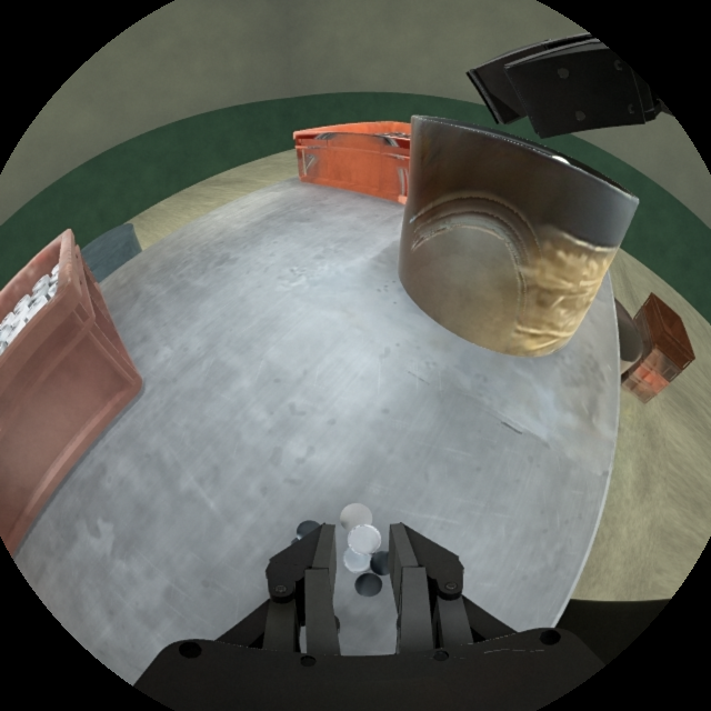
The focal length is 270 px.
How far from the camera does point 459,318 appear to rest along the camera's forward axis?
0.216 meters

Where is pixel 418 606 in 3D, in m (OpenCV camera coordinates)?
(0.018, 0.072, 0.054)

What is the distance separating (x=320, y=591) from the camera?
0.205 ft

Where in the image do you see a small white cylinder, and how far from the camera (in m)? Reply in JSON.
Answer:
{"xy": [369, 543], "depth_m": 0.131}

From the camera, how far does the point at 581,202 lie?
10.6 cm

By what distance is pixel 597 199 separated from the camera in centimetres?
10.0

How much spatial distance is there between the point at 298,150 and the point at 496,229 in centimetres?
49.6

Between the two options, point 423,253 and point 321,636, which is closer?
point 321,636

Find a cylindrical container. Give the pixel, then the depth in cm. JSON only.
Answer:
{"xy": [494, 220], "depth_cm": 14.5}

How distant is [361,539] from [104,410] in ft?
0.746

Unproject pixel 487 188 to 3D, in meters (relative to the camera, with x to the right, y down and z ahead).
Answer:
(0.081, -0.103, 0.134)

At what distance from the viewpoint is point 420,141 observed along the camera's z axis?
15.6 centimetres

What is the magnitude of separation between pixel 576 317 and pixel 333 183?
473mm

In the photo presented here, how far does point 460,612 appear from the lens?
0.052 meters

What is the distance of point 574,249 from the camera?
5.16 inches

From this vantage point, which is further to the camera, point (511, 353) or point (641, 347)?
point (641, 347)

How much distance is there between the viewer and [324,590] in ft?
0.208

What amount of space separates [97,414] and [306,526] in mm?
201

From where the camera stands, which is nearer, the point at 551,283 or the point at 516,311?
the point at 551,283

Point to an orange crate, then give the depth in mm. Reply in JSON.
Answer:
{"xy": [380, 166], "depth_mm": 383}
